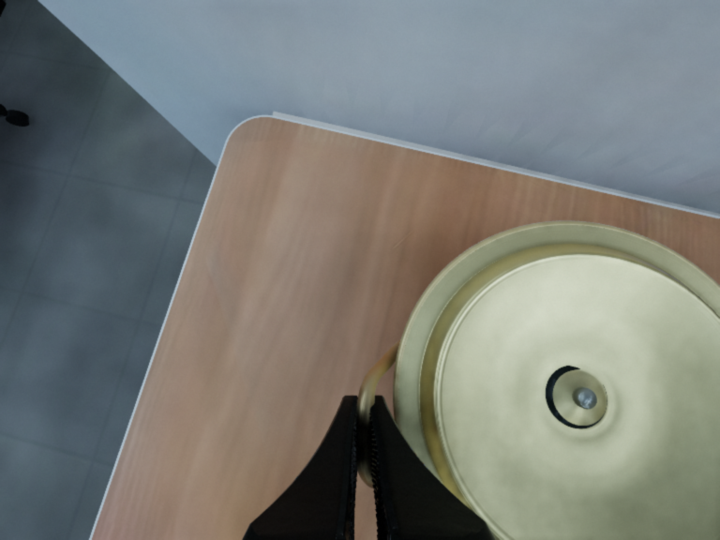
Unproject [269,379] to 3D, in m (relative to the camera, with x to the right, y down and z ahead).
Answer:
(-0.069, 0.083, 0.217)

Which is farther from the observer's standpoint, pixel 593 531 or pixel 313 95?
pixel 313 95

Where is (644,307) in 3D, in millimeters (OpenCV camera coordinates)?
(129, 17, 129)

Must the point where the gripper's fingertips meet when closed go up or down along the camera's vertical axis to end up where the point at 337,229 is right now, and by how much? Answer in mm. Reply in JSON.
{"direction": "up", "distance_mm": 98}

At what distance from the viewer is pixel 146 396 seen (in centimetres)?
21.8

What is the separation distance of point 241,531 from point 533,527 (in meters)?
0.19

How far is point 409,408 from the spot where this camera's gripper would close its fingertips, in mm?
21

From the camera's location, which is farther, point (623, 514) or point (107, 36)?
point (107, 36)

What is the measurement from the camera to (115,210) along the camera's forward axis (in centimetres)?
104.0

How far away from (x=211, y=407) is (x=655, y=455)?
25.9 centimetres

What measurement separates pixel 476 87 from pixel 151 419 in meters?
0.32

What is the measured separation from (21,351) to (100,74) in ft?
3.52

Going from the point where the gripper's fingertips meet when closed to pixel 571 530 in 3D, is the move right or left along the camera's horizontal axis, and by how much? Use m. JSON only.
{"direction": "right", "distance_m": 0.086}

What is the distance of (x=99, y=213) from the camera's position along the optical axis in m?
1.04

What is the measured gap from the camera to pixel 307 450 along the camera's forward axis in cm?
20.8

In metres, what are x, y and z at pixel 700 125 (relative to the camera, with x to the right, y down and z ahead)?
(0.188, -0.080, 0.157)

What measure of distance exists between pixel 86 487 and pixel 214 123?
1262 millimetres

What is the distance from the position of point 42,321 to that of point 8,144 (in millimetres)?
713

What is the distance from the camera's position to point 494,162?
9.30 inches

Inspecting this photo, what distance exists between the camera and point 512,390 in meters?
0.13

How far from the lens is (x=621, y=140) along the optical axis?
18.1cm

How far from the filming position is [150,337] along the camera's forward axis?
96.7cm

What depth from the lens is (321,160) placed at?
9.51 inches

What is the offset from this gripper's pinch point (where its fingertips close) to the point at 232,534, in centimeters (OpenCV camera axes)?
(-9.2, 12.4, 7.3)

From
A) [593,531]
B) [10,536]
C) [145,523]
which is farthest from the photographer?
[10,536]

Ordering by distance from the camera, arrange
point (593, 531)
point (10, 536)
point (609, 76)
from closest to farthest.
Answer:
point (593, 531) → point (609, 76) → point (10, 536)

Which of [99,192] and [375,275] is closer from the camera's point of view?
[375,275]
